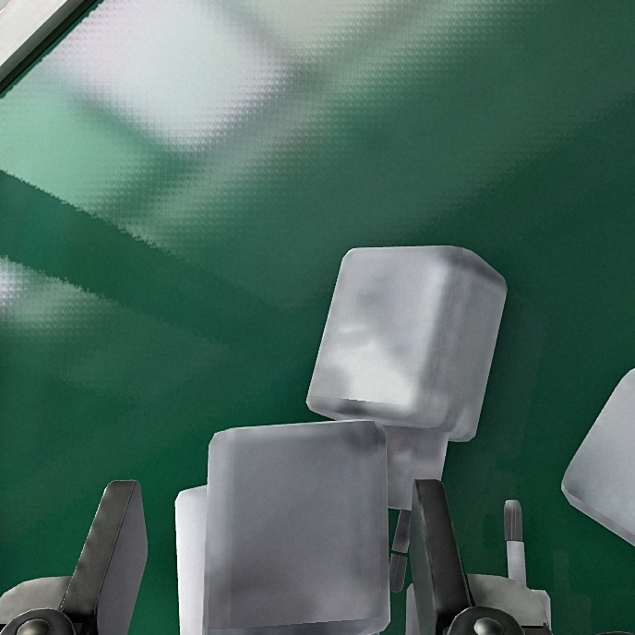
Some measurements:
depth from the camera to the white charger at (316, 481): 6.3 inches
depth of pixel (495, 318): 7.8 inches
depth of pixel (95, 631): 5.2 inches
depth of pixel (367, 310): 7.6 inches
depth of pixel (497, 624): 4.8 inches
